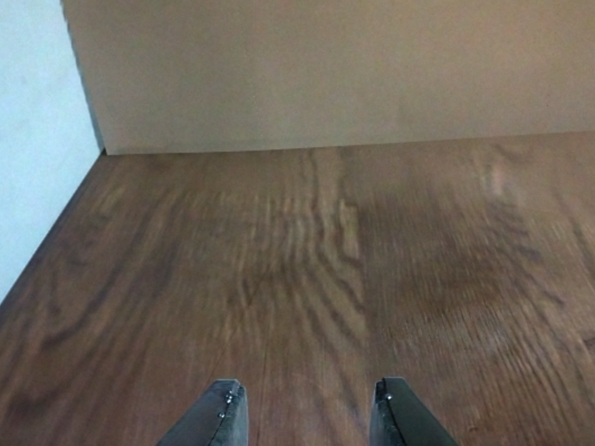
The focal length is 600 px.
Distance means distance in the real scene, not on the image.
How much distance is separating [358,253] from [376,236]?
3.6 cm

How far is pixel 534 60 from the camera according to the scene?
0.769 metres

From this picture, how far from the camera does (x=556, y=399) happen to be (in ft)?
1.498

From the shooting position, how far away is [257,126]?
2.675ft

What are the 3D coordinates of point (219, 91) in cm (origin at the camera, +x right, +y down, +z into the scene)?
(-10.2, -17.2, 79.0)

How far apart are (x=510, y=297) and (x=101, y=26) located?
581 millimetres

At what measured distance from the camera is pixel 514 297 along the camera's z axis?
1.821 feet

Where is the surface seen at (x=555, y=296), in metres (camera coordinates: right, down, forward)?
(0.238, 0.067, 0.553)

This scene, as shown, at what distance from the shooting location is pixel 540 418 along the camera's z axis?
44.3 cm

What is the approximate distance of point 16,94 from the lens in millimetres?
638

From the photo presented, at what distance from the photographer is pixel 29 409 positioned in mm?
483

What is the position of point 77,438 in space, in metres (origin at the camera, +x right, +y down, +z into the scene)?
(-0.165, 0.163, 0.457)

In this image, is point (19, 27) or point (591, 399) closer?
point (591, 399)

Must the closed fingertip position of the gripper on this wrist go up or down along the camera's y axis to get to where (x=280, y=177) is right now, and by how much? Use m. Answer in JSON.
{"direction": "up", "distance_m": 0.087}

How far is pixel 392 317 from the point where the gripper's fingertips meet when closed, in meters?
0.459

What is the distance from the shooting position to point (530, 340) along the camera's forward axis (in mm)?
509

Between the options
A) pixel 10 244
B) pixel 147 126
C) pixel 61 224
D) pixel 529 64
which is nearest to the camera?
pixel 10 244

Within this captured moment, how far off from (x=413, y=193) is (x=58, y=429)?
0.453 meters

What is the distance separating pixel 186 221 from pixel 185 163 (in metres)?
0.146

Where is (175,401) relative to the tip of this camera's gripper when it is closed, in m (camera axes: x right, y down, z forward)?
(-0.098, 0.112, 0.383)

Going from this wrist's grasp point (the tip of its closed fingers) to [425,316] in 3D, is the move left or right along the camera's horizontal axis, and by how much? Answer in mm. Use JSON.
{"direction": "right", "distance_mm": 114}

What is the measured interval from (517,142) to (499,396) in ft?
1.466

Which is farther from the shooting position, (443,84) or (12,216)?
(443,84)

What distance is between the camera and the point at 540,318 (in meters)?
0.530

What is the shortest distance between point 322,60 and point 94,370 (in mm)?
464

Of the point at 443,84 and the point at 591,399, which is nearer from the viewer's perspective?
the point at 591,399

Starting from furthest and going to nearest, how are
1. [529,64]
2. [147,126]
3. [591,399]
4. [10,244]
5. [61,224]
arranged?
[147,126]
[529,64]
[61,224]
[10,244]
[591,399]
